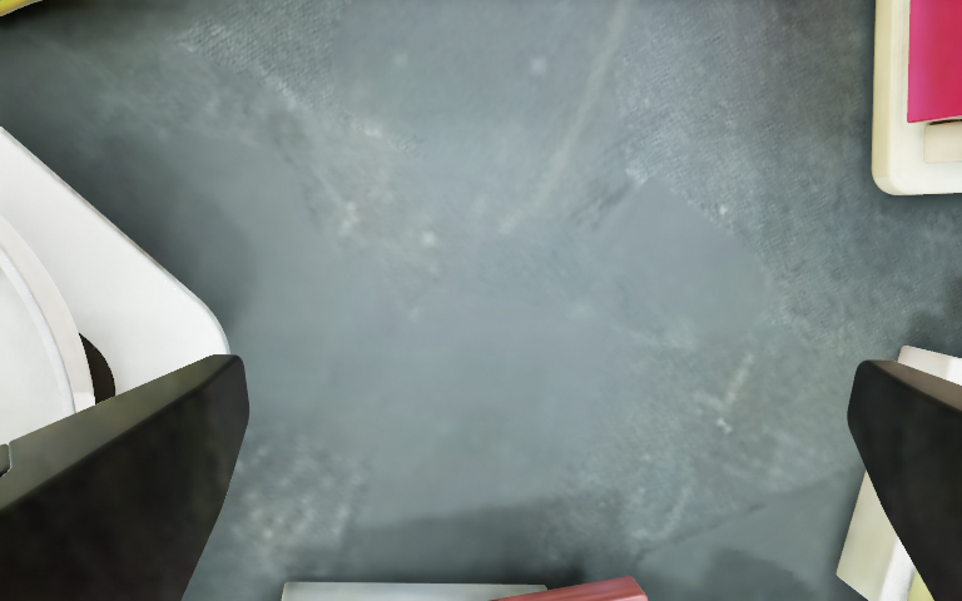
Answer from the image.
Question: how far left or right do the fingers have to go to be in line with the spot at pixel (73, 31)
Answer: 106 millimetres to the left.

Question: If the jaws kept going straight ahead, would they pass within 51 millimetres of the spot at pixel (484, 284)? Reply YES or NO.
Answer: YES.

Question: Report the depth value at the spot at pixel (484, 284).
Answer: 202 millimetres.

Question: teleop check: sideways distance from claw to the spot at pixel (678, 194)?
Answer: 42 millimetres to the right.

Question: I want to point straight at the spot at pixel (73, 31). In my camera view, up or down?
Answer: Up.

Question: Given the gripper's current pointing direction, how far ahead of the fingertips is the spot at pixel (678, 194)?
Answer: 105 millimetres.

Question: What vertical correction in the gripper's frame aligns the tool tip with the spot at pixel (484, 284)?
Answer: 19 millimetres down.

